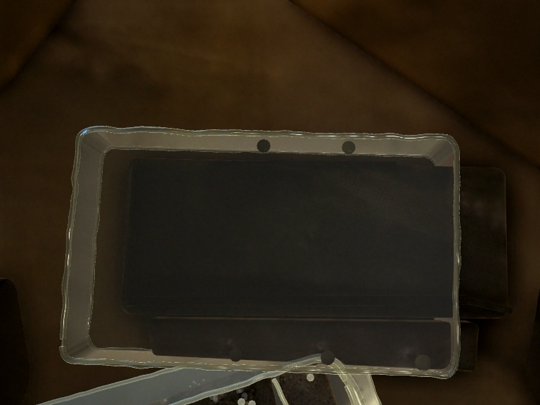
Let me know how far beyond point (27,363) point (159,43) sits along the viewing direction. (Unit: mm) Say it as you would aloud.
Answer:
Twenty-eight millimetres
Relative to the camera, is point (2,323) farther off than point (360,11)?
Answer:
No
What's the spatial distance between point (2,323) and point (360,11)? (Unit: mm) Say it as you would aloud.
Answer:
Eighty-four millimetres
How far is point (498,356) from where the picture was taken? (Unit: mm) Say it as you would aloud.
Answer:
One hundred twenty millimetres
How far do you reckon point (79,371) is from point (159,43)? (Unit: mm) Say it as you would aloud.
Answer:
Seventy millimetres
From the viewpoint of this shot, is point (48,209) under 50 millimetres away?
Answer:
No
